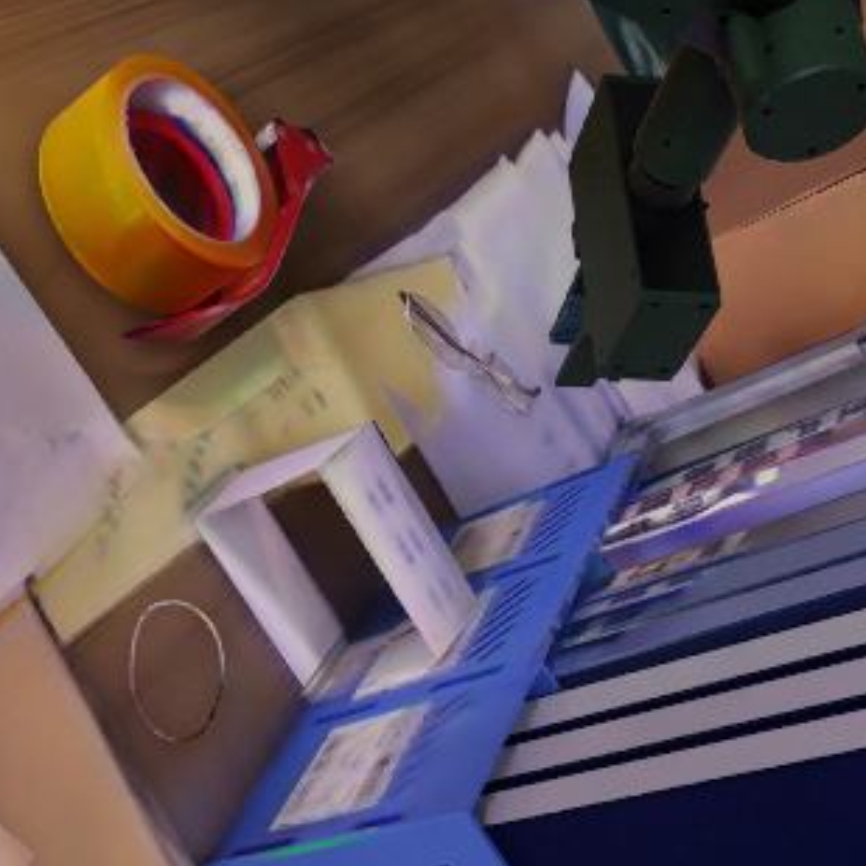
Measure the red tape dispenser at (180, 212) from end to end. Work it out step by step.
True size ≈ 12.6 cm
Edge pixels: (45, 137), (277, 267)
Size in pixels = √((277 - 45)² + (267 - 137)²) = 266 px
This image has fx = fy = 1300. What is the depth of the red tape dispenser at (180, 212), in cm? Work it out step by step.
Depth = focal length × true size / size in pixels = 1300 × 12.6 / 266 = 61.6 cm
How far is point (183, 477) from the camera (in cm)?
62.5
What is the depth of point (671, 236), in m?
0.666
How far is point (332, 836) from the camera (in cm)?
50.9
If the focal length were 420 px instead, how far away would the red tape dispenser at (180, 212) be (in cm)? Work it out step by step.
Depth = focal length × true size / size in pixels = 420 × 12.6 / 266 = 19.9 cm
